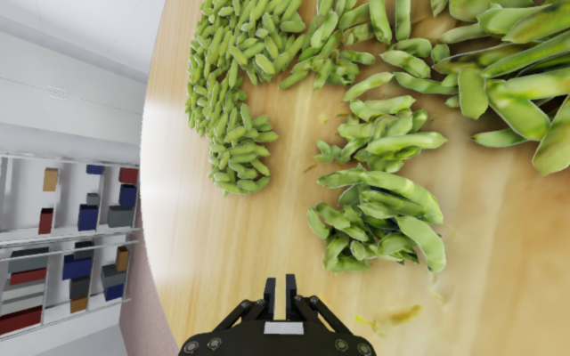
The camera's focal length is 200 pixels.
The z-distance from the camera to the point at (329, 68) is 20.4 centimeters.
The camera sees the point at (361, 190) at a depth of 16.1 centimeters.
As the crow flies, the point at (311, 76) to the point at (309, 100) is 2.9 centimeters.
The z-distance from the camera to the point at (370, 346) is 9.3 centimeters.
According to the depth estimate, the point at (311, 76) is 23.8 centimeters from the camera.
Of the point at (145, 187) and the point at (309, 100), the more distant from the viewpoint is the point at (145, 187).
